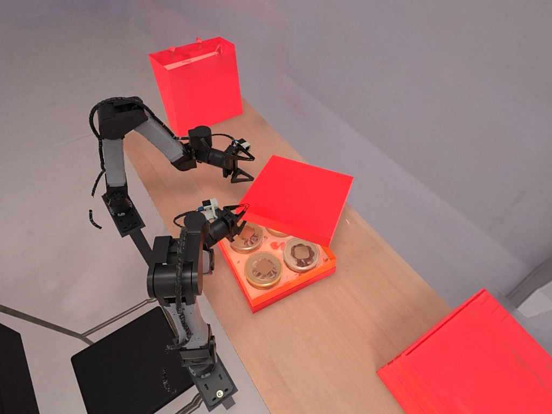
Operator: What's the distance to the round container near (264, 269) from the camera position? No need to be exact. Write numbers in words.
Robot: ninety-seven centimetres
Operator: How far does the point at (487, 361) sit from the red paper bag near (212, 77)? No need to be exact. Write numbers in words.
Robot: one hundred twenty-five centimetres
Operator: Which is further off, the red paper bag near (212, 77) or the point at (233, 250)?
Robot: the red paper bag near (212, 77)
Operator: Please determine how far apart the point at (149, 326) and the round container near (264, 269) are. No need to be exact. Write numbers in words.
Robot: sixty-two centimetres
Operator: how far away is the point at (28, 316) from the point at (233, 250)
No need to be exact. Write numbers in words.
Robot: sixty-eight centimetres
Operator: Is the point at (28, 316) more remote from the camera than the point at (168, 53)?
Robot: no
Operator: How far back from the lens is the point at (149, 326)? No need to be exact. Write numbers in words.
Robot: one hundred twenty-eight centimetres
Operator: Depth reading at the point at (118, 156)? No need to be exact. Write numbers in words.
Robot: ninety-nine centimetres
